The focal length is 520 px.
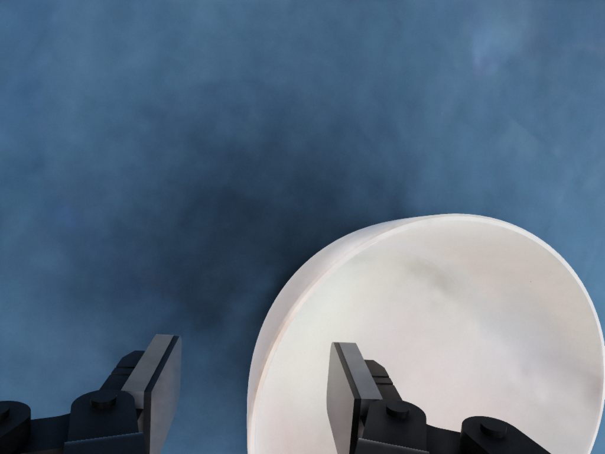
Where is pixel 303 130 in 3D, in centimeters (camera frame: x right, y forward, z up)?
(0.0, 18.1, 3.4)

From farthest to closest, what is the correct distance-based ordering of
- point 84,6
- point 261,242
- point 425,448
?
1. point 261,242
2. point 84,6
3. point 425,448

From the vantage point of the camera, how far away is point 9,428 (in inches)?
3.68

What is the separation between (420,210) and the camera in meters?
0.20

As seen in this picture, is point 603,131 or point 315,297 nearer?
point 315,297

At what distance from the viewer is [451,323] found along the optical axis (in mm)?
202

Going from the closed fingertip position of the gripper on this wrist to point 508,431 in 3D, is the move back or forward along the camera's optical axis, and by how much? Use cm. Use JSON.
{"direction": "back", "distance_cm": 4.3}

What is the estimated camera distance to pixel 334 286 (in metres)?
0.19

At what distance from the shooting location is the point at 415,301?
198 millimetres

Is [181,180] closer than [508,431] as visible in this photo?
No

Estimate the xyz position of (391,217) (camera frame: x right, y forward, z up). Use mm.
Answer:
(34, 196, 4)

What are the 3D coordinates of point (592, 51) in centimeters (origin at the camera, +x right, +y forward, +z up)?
(11.9, 21.3, 7.2)

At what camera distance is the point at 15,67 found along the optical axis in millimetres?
152

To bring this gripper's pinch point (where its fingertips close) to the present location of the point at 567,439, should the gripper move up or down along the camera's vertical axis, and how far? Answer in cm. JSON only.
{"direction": "down", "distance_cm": 2.9}

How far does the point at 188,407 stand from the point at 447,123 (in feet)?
0.46

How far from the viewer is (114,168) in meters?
0.16

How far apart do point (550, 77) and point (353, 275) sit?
0.12 meters

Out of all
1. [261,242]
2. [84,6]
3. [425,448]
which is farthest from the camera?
[261,242]

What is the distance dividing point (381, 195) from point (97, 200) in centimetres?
9.9

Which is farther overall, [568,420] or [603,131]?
[603,131]

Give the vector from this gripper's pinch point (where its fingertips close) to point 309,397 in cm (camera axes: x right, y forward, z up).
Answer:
(1.6, 4.2, -2.0)

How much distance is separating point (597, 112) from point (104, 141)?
19.6 centimetres

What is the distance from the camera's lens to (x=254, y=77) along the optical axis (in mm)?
173

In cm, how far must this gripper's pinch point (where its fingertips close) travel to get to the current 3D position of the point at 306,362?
4.3

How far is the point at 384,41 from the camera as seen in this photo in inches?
7.30

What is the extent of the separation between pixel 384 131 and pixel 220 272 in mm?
78

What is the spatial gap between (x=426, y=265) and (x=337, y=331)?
0.04 meters
